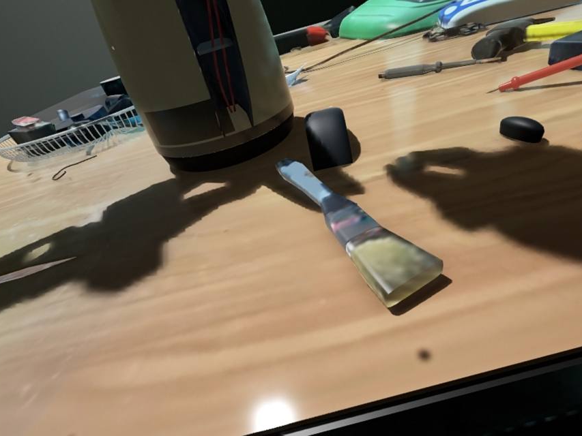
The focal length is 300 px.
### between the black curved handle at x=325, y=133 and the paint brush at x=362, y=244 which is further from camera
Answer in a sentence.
The black curved handle, it's more distant.

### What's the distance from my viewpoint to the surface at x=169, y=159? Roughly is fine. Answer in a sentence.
The depth is 29 centimeters.

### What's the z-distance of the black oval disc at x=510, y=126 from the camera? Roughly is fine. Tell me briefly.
Close to 19 centimeters.

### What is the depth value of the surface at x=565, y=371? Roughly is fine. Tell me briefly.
9 centimeters or so.

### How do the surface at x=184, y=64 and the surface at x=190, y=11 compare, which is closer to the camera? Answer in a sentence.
That would be the surface at x=190, y=11.

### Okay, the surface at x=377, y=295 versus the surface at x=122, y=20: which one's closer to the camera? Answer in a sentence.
The surface at x=377, y=295 is nearer.

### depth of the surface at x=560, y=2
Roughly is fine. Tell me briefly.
Looks like 48 centimeters.

